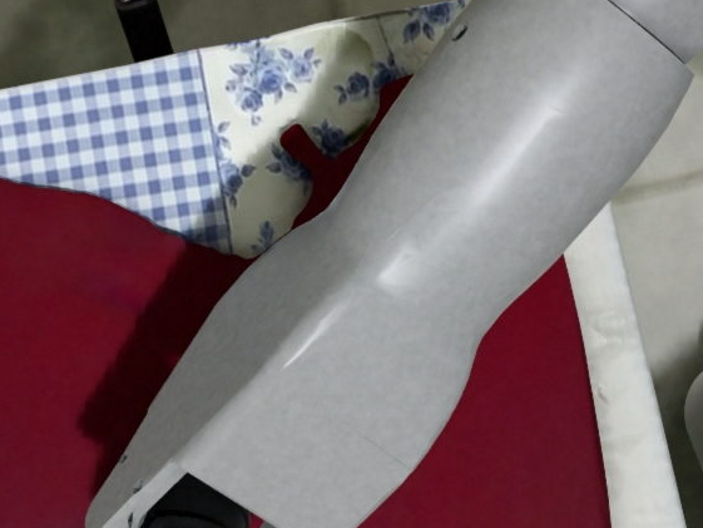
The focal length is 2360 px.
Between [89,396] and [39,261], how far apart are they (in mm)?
79

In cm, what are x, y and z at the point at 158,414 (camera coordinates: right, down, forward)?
(-8.8, 6.9, 107.6)

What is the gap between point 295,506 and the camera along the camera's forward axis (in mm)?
1054

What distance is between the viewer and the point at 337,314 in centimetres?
102.0

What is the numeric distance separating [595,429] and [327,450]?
27.5 cm

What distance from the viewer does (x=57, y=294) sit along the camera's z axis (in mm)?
1275

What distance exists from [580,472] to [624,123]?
303 mm

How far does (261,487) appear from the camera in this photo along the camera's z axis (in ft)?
3.429

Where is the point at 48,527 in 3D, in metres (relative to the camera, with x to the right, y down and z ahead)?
(-0.162, 0.140, 1.259)

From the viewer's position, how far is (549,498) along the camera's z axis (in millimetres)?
1264

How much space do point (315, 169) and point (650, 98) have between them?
1.011ft

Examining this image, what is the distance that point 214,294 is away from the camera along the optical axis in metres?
1.278

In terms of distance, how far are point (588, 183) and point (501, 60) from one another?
0.066 meters

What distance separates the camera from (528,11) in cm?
101.5

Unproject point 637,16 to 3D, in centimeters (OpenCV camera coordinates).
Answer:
(12.3, -10.6, 101.4)

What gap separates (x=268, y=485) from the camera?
1.045m

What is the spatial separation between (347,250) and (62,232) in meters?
0.293

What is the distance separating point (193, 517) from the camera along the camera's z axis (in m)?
1.068
